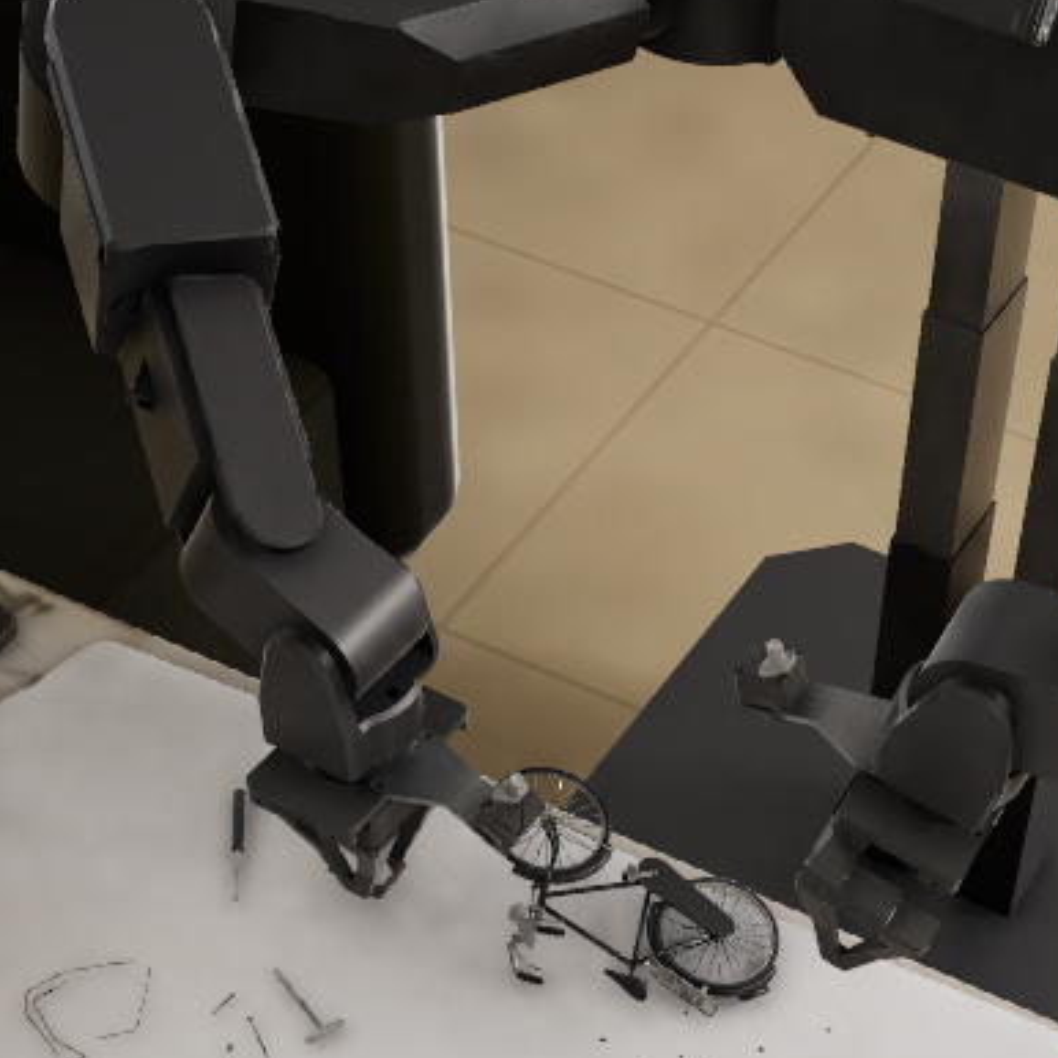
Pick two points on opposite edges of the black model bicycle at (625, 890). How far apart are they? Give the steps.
Actual size ≈ 14.2 cm
Opposite edges: (513, 870), (775, 918)
Apparent size = sqrt((775 - 513)^2 + (918 - 870)^2) = 266 px
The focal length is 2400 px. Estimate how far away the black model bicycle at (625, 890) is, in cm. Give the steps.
Depth = focal length * actual size / apparent size = 2400 * 14.2 / 266 = 128.1 cm
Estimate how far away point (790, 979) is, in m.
1.273
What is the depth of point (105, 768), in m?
1.334
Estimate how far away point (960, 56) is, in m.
1.308
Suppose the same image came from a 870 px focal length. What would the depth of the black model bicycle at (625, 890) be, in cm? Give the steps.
Depth = focal length * actual size / apparent size = 870 * 14.2 / 266 = 46.4 cm
